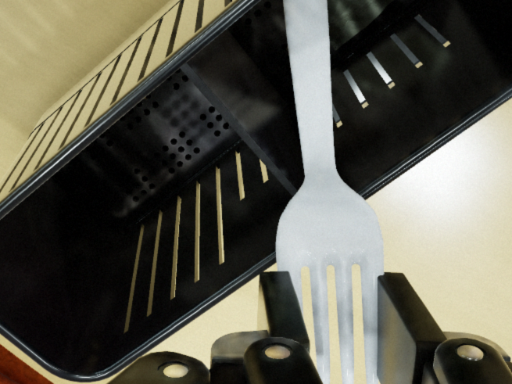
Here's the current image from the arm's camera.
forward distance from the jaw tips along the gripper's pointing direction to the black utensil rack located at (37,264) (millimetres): 71
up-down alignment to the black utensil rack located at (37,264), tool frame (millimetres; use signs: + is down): 17
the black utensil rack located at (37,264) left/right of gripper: left
